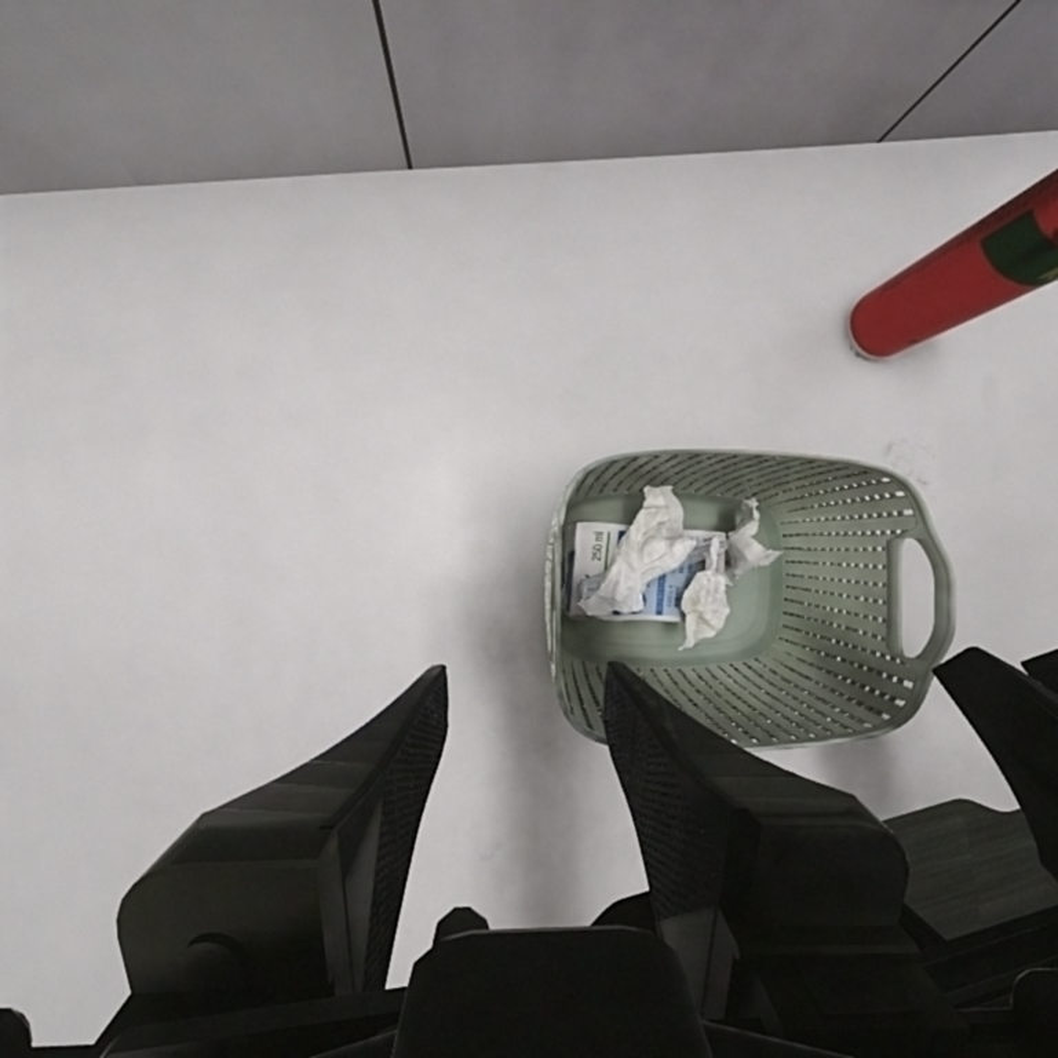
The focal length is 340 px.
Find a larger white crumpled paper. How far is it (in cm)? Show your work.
Position in the image: (657, 544)
Endpoints: (615, 610), (678, 501)
Size in pixels = √((678 − 615)² + (610 − 501)²) = 126 px
Real size ≈ 8.2 cm
Distance from the camera = focal length × real size ÷ size in pixels = 340 × 8.2 ÷ 126 = 22.1 cm
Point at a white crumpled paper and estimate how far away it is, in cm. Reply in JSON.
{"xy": [740, 547], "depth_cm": 22.0}
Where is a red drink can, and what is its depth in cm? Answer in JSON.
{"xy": [1010, 272], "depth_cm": 20.3}
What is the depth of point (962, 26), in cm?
22.9
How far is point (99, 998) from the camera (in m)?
0.23
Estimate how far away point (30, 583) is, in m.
0.23
